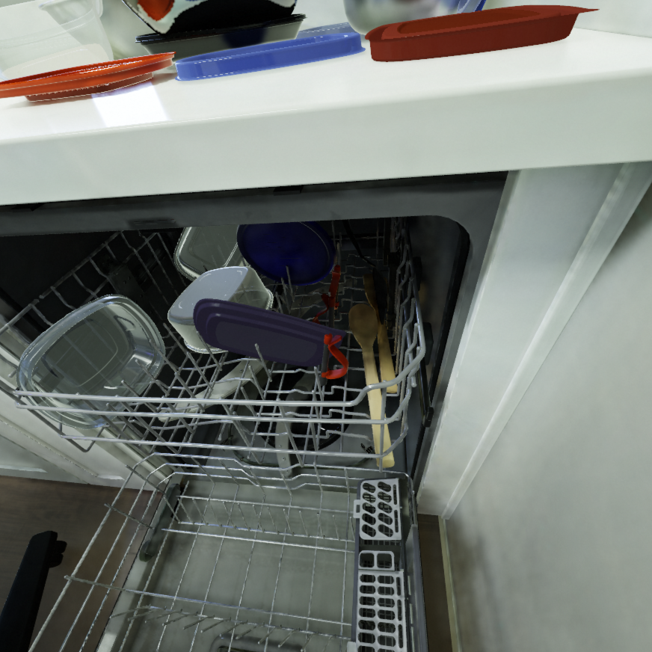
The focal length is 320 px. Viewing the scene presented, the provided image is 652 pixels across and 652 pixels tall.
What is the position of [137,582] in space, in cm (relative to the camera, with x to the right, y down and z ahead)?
(-37.1, 50.7, 61.1)

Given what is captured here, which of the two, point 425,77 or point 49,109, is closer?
point 425,77

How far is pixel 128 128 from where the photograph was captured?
179mm

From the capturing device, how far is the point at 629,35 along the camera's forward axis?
20.3 centimetres

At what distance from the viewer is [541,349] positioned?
302 mm

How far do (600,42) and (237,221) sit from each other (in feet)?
0.891

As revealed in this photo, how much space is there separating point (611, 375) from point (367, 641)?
56.1 centimetres

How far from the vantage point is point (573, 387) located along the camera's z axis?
0.268 metres

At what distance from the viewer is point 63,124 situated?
20.5 centimetres

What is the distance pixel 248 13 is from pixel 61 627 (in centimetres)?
125.7

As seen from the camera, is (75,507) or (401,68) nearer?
(401,68)

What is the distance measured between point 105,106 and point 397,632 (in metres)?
0.631

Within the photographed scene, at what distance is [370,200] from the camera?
25.2 centimetres

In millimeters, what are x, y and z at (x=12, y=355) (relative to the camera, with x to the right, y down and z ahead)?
(-443, 43, 442)

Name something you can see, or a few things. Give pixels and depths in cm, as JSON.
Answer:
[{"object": "blue lid", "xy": [214, 67], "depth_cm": 27.2}, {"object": "dark red lid", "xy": [503, 36], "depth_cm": 20.9}, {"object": "purple lid", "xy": [235, 324], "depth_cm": 42.1}, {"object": "bright red lid", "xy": [105, 74], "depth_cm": 28.6}, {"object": "grey cutlery basket", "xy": [387, 557], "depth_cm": 51.6}, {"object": "clear plastic container", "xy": [17, 25], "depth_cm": 30.2}]

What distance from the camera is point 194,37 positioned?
0.374 m

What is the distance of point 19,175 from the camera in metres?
0.206

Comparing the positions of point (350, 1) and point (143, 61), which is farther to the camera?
point (350, 1)
